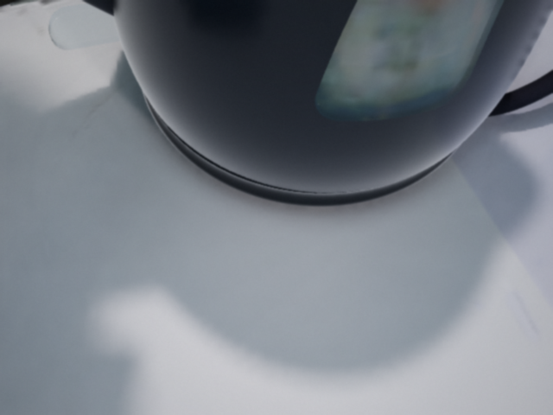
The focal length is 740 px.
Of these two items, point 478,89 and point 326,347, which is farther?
point 326,347

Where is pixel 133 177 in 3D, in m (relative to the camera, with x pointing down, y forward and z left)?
(-0.011, 0.282, 0.055)

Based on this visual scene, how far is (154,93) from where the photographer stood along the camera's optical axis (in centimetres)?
25.1

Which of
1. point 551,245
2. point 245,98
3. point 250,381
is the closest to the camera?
point 245,98

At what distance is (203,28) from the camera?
0.655 ft

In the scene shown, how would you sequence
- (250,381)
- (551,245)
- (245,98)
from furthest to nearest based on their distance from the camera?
(551,245), (250,381), (245,98)

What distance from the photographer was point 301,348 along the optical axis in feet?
0.841

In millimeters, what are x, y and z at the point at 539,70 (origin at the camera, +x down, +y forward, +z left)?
(-58, 314, -112)

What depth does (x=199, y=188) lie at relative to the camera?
281 mm

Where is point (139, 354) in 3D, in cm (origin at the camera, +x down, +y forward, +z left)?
(5.0, 25.3, 4.7)

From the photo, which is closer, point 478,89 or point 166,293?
point 478,89

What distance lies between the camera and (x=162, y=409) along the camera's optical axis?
0.804 feet

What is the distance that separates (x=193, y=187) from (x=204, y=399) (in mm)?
80

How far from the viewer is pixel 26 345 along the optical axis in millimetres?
252

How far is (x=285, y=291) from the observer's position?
26.5 cm

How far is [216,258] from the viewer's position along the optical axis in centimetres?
26.9

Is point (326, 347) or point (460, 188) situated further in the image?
point (460, 188)

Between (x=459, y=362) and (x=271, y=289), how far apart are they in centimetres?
7.0

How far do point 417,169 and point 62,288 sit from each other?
13.3cm

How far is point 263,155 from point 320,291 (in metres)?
0.058

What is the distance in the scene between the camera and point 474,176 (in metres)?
0.290

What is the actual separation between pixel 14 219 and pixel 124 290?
5.1 centimetres

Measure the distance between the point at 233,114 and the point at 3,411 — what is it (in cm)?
12.3
